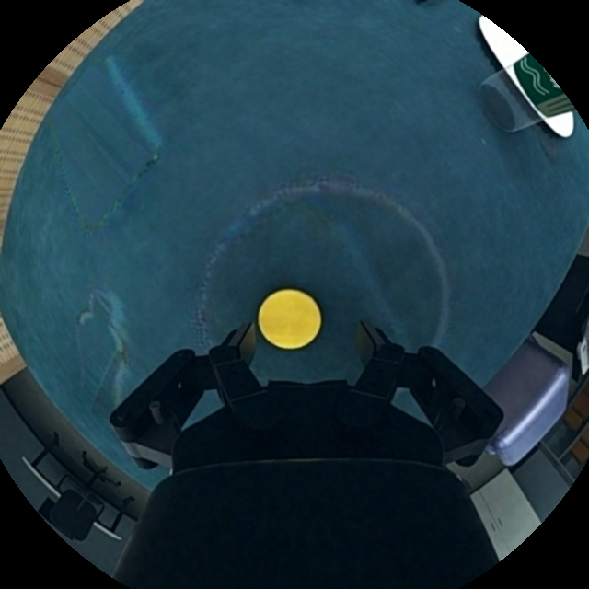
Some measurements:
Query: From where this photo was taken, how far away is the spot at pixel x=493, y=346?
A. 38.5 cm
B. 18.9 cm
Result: B.
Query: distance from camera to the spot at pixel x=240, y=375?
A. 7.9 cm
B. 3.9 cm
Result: A.
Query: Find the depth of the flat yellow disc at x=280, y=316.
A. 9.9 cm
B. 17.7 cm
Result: B.
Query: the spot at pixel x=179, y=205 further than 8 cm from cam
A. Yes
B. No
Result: A.
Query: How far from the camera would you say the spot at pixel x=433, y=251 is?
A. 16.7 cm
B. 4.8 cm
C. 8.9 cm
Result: A.
